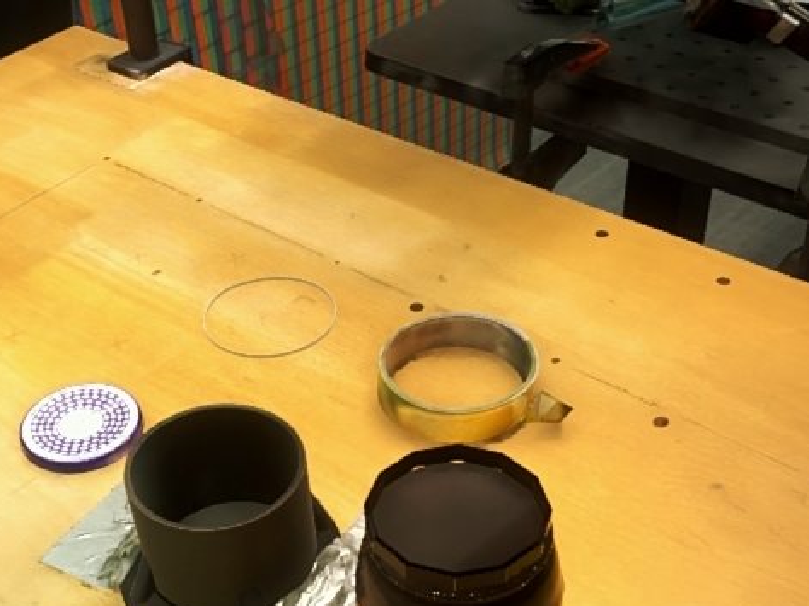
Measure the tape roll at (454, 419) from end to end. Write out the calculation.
Physical size: about 8.4 cm
Edge pixels: (377, 395), (539, 359)
Size in the image = sqrt((539 - 377)^2 + (395 - 359)^2) = 166 px
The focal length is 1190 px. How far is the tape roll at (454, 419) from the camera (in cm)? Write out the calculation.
Distance = focal length * physical size / size in the image = 1190 * 8.4 / 166 = 60.2 cm
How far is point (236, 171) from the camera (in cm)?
84.0
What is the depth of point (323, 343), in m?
0.677
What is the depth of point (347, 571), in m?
0.540
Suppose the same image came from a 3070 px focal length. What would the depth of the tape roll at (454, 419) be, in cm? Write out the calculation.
Distance = focal length * physical size / size in the image = 3070 * 8.4 / 166 = 155.3 cm
